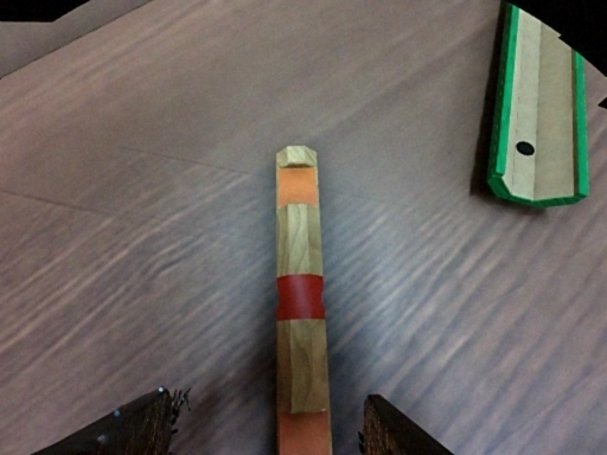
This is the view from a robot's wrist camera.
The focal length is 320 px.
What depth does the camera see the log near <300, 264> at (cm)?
13.2 cm
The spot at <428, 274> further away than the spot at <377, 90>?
no
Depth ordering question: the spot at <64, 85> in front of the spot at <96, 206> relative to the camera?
no
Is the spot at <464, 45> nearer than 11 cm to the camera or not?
no
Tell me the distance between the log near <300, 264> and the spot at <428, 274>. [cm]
6.4 cm
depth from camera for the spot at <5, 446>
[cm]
12.9 cm
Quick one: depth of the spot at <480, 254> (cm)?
15.3 cm
